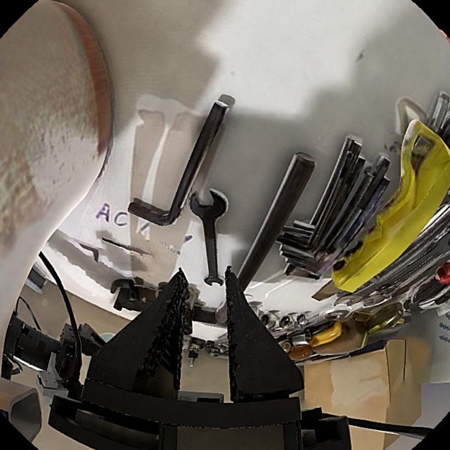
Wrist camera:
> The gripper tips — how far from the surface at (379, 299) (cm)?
20.9 centimetres
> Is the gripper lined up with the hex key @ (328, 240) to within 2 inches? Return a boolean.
False
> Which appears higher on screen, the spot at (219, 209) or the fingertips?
The spot at (219, 209)
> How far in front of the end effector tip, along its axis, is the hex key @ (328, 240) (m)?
0.009 metres
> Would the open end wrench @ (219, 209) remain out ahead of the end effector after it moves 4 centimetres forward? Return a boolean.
False
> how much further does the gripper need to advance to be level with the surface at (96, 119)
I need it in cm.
1.2 centimetres
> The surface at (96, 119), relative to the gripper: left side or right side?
Left
